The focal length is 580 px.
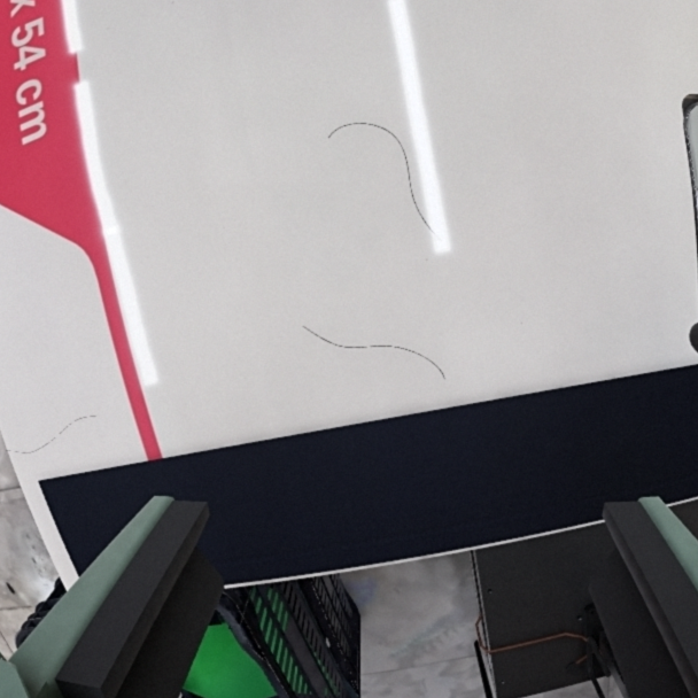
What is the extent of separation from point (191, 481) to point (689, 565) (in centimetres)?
35.4

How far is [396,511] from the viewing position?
15.10 inches

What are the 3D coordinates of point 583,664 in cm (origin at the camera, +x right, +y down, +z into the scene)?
(43.8, 59.3, 91.2)

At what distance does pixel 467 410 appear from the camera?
36.6 centimetres

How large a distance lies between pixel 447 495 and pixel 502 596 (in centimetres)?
62.0

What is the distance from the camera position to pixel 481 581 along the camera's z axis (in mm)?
875

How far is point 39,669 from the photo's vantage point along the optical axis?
0.06 m

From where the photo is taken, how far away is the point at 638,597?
0.09 m

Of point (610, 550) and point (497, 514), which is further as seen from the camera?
point (610, 550)

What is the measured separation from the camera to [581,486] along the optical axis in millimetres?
375

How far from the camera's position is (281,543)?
39.2cm

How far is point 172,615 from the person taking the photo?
0.304ft

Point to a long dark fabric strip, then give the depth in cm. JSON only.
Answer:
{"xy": [398, 512], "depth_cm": 38.4}

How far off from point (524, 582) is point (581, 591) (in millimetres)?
113

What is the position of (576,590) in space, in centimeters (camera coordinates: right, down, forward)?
(38.9, 41.3, 87.6)

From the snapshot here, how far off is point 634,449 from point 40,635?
0.39 meters
